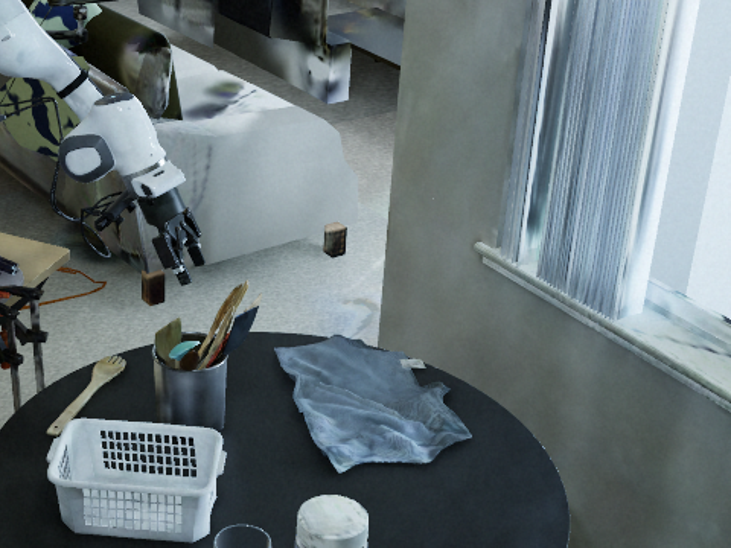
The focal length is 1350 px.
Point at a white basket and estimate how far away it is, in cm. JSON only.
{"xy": [181, 513], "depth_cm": 225.6}
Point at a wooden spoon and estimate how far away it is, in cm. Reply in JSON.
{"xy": [227, 303], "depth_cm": 252.3}
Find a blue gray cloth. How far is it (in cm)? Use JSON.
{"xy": [383, 413], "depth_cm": 262.3}
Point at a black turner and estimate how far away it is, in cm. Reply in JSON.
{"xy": [233, 343], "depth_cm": 245.2}
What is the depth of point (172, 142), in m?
4.338
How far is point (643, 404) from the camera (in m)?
2.743
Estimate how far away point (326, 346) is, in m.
2.847
